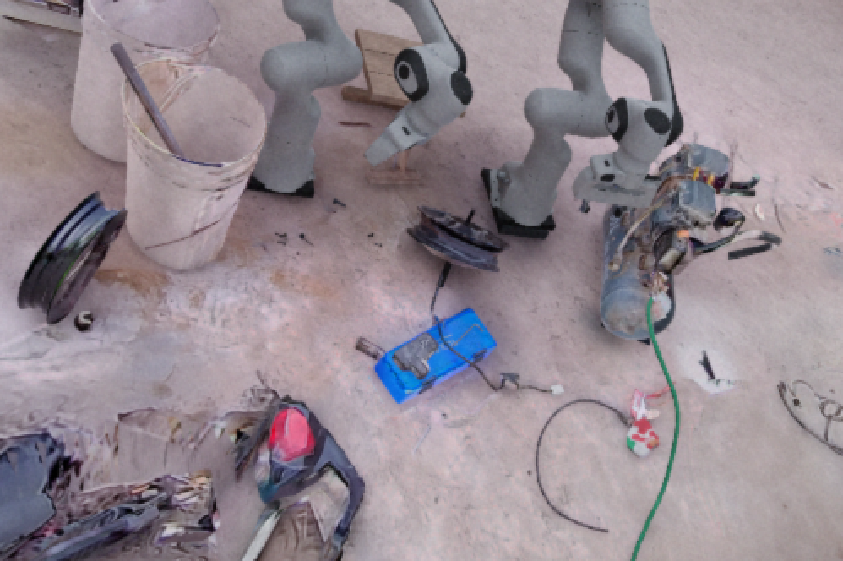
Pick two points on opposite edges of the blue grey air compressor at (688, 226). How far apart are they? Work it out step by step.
True size ≈ 53.4 cm
Endpoints: (601, 294), (758, 174)
Apparent size = √((758 − 601)² + (294 − 174)²) = 198 px
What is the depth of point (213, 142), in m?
2.532
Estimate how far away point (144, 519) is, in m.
2.247
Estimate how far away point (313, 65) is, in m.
2.499
